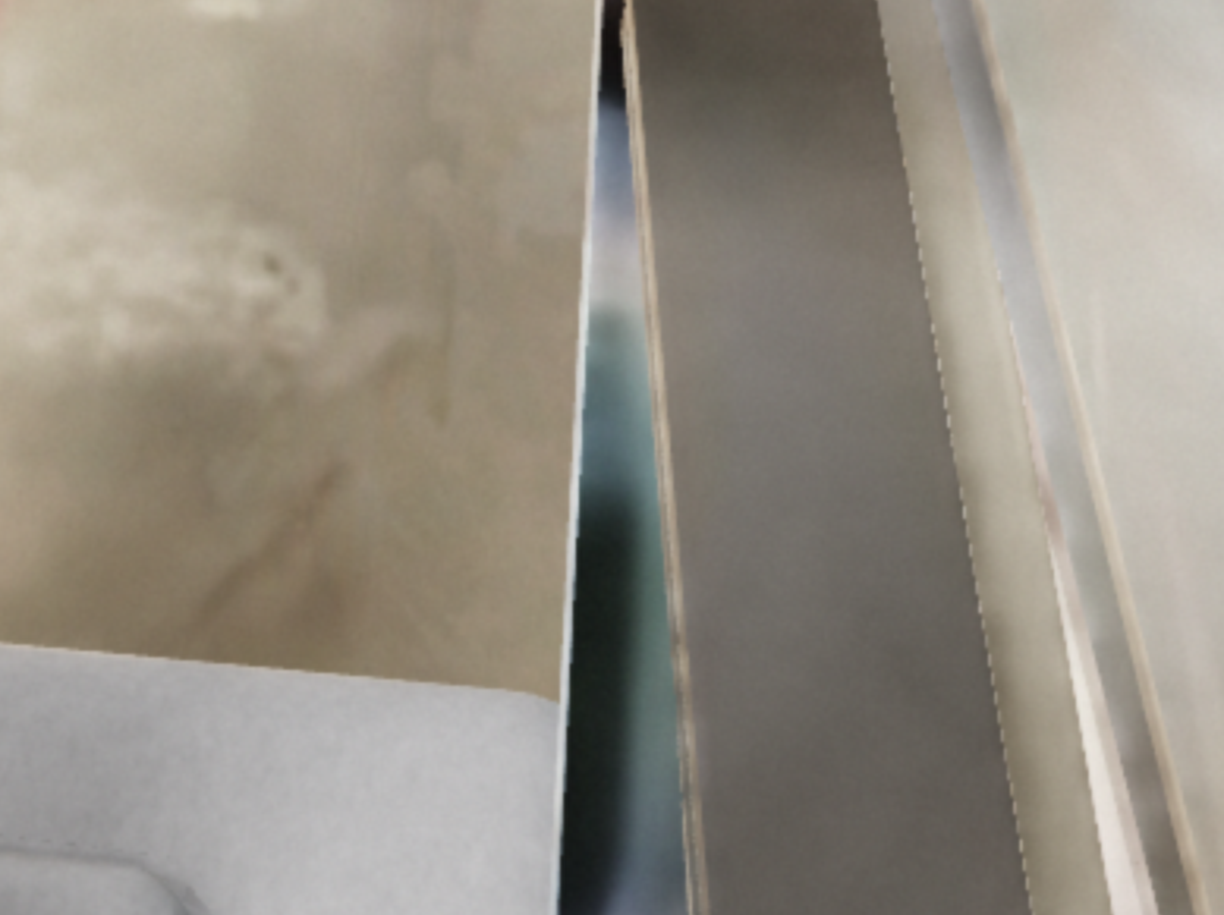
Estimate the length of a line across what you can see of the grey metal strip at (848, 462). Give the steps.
Real size ~ 2.9 cm
Endpoints: (664, 478), (952, 454)
Size in the image = sqrt((952 - 664)**2 + (478 - 454)**2) = 289 px
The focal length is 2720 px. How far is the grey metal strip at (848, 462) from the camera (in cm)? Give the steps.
Distance = focal length * real size / size in the image = 2720 * 2.9 / 289 = 27.3 cm
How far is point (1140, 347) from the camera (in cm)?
28.9
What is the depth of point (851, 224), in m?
0.293
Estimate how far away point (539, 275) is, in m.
1.369
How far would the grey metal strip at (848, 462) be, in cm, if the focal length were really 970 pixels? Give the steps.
Distance = focal length * real size / size in the image = 970 * 2.9 / 289 = 9.7 cm
